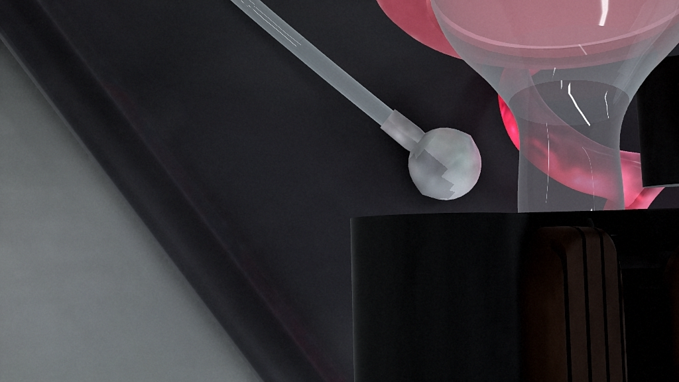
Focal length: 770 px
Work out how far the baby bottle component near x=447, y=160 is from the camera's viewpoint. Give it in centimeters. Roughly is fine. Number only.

18

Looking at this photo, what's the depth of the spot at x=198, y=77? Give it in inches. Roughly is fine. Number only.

7

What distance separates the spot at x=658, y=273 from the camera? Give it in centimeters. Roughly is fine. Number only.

8

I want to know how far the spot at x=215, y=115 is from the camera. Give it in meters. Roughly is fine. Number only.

0.18

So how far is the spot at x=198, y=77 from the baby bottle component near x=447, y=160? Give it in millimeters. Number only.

62

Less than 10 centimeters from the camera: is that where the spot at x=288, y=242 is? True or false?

false

